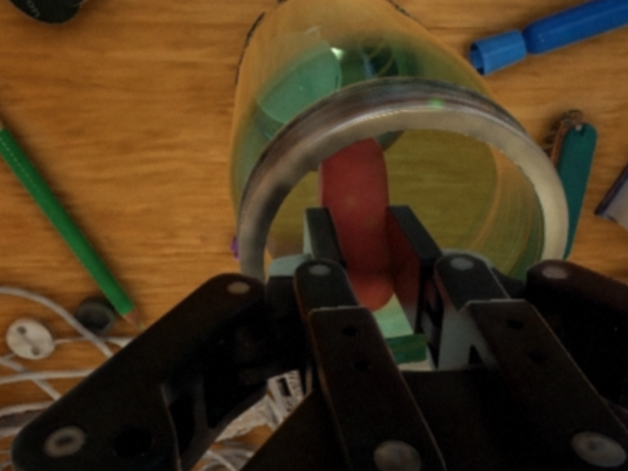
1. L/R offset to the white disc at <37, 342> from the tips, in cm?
17.3 centimeters to the left.
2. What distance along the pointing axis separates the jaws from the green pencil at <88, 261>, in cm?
14.5 centimeters.
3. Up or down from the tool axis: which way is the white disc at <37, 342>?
Down.
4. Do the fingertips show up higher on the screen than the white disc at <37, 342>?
Yes.
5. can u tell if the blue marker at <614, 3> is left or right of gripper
Right.
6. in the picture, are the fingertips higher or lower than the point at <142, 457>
Higher.
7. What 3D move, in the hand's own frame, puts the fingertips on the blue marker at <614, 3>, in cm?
14.1 centimeters to the right, then 6.3 centimeters up, then 12.1 centimeters forward.
